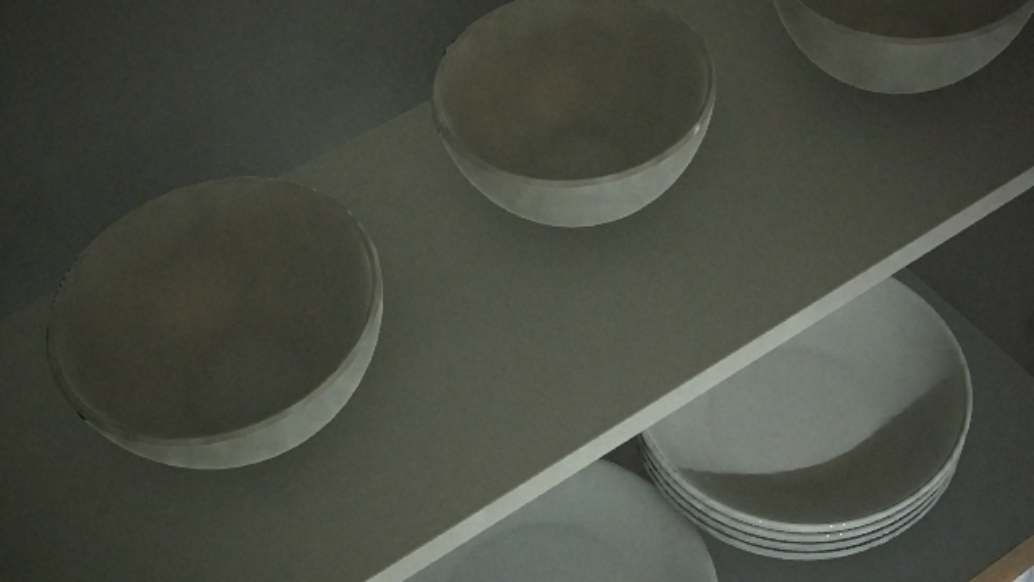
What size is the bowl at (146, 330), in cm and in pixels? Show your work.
Actual size ~ 13.6 cm
Edges: (47, 322), (380, 322)
Apparent size = 380 - 47 = 333 px
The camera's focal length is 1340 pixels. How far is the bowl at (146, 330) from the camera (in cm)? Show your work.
Distance from the camera = focal length * actual size / apparent size = 1340 * 13.6 / 333 = 54.7 cm
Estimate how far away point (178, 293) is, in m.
0.588
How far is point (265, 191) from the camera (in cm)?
57.3
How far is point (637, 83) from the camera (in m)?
0.641
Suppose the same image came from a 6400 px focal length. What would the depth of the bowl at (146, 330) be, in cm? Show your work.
Distance from the camera = focal length * actual size / apparent size = 6400 * 13.6 / 333 = 261.4 cm
